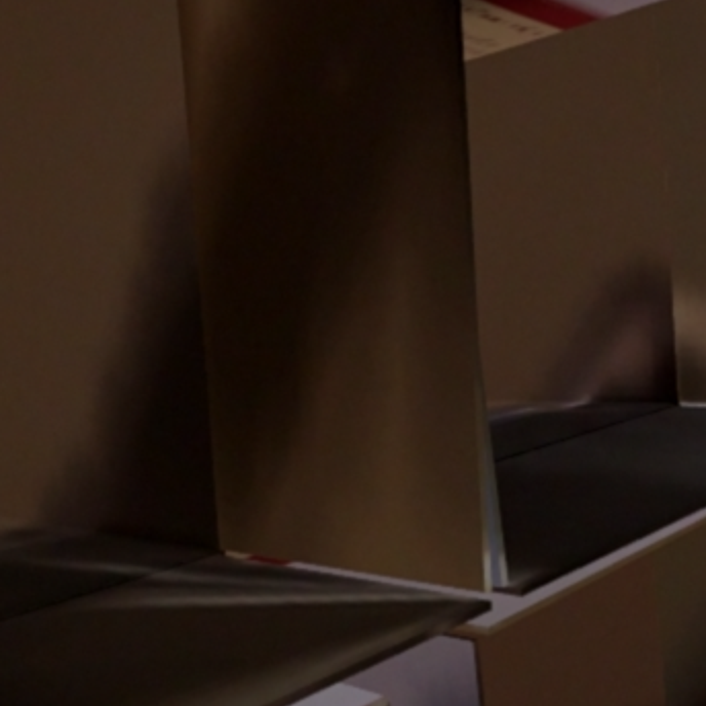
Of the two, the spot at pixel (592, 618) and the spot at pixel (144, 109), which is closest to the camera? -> The spot at pixel (144, 109).
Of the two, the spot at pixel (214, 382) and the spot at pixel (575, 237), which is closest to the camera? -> The spot at pixel (214, 382).
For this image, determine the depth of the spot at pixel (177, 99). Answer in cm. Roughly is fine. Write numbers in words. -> Twenty-three centimetres.
